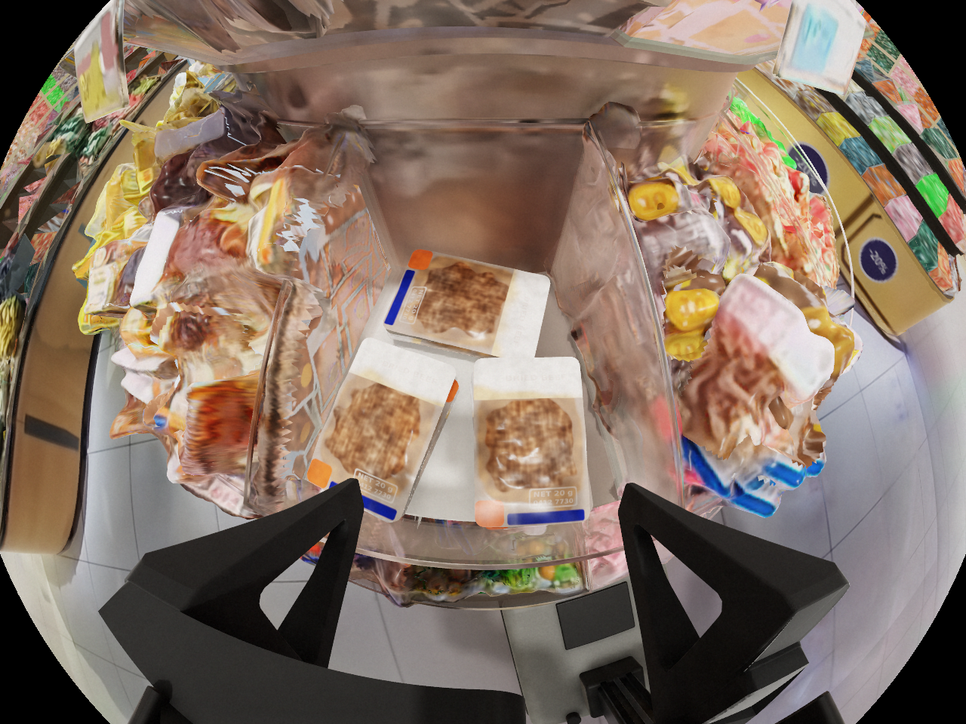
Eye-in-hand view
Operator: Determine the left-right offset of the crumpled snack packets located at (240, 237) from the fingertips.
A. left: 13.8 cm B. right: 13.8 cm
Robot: A. left: 13.8 cm
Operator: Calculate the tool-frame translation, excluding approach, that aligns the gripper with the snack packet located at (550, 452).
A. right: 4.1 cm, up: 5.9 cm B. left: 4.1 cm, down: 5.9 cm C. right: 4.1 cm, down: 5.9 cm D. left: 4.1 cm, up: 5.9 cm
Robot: C. right: 4.1 cm, down: 5.9 cm
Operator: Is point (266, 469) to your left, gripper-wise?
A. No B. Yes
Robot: B. Yes
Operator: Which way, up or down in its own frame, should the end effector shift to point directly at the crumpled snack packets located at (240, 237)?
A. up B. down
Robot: A. up
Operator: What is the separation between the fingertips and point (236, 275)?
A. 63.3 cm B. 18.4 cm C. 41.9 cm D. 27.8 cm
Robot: B. 18.4 cm
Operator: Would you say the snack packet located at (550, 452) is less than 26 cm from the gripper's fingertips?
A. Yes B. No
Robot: A. Yes
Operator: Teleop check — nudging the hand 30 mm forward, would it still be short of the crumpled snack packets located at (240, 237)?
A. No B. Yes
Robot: B. Yes
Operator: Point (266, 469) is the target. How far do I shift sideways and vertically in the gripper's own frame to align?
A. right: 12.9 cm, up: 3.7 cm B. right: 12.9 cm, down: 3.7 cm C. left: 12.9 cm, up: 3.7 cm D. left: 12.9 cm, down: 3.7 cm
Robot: D. left: 12.9 cm, down: 3.7 cm
